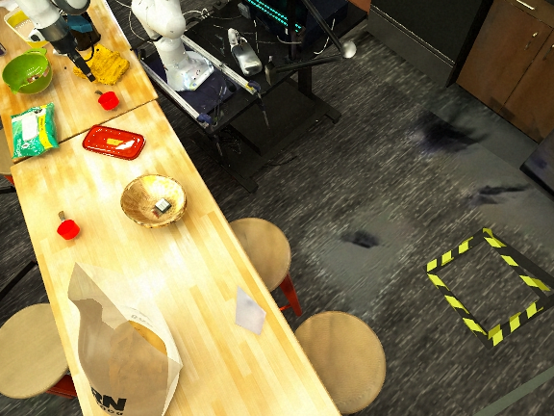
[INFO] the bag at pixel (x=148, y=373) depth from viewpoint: 0.84 m
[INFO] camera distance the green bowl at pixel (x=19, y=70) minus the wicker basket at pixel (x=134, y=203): 0.33 m
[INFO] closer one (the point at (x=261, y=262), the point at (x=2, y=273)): the point at (x=261, y=262)
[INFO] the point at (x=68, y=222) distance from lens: 1.32 m
